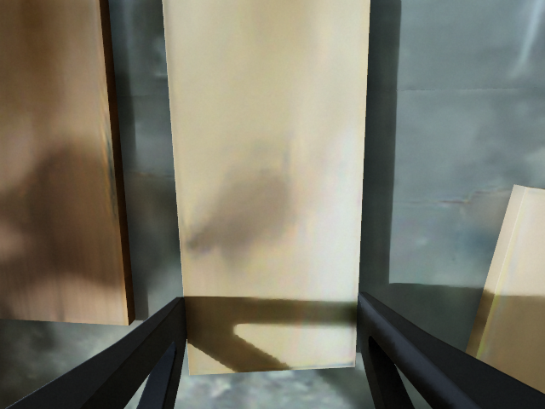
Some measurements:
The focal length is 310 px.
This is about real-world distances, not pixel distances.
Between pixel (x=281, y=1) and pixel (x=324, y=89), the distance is three centimetres.
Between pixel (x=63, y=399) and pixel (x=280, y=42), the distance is ten centimetres.
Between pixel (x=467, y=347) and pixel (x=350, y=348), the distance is five centimetres.
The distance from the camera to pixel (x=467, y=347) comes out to twelve centimetres.
